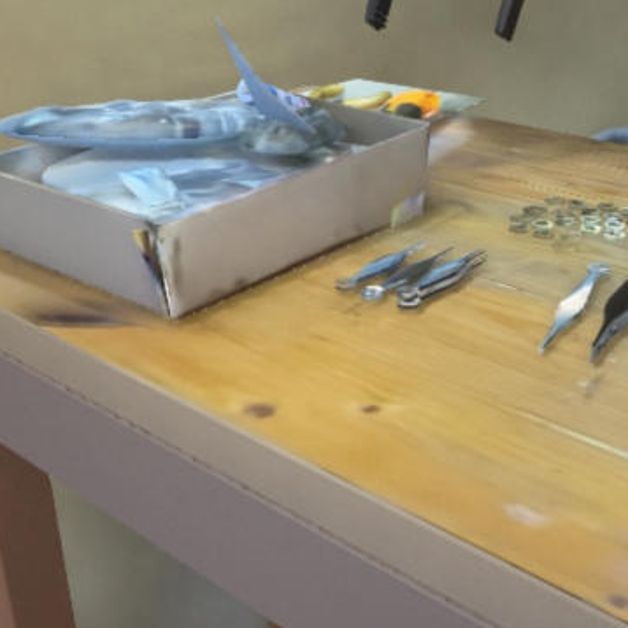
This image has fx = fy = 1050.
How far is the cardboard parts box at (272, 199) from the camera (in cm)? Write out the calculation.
Real span: about 22.5 cm
Edge pixels: (8, 250), (426, 170)
Span in the image = sqrt((426 - 8)^2 + (250 - 170)^2) = 426 px
Distance from the camera = focal length * real span / span in the image = 1050 * 22.5 / 426 = 55.5 cm
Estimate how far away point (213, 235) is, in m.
0.474
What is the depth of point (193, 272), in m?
0.472
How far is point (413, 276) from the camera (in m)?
0.509
